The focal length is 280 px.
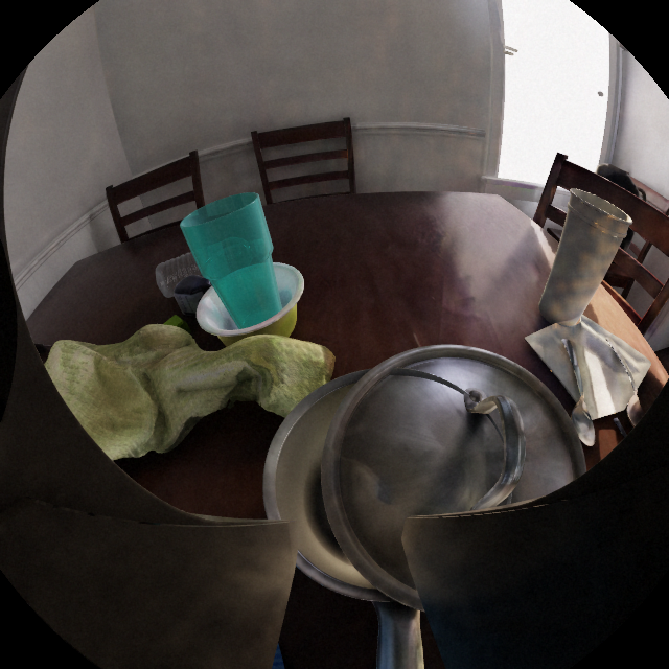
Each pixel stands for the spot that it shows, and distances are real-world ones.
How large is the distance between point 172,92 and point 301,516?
1524 millimetres

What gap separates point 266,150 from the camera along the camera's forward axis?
1053 mm

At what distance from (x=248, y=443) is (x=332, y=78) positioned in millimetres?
1304

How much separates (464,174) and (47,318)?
5.701ft

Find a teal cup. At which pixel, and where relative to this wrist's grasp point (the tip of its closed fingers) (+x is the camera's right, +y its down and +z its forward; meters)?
[243,256], offset (-0.092, -0.139, 0.173)

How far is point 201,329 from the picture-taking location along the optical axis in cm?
37.2

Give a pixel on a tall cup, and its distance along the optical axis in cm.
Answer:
(582,267), 23.8 cm

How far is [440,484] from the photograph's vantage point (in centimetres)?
13.5

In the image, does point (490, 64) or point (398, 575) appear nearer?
point (398, 575)

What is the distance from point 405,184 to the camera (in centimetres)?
119.3

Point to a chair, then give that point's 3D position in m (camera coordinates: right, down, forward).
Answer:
[282, 133], at (-0.217, -0.844, 0.958)

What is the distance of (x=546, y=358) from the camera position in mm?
276

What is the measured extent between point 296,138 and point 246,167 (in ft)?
0.935

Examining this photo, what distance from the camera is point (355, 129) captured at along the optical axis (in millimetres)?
987

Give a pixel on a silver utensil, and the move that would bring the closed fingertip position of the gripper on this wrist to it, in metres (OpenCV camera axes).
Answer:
(636, 409), offset (0.373, 0.028, 0.119)

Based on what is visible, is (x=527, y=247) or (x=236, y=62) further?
(x=236, y=62)

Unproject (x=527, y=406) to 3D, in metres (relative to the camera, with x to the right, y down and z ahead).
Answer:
(0.143, 0.053, 0.171)

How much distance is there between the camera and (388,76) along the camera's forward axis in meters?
0.816

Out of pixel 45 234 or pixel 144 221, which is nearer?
pixel 45 234

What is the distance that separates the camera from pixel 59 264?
652 mm

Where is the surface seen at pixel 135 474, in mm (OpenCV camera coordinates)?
(-215, 150, 224)
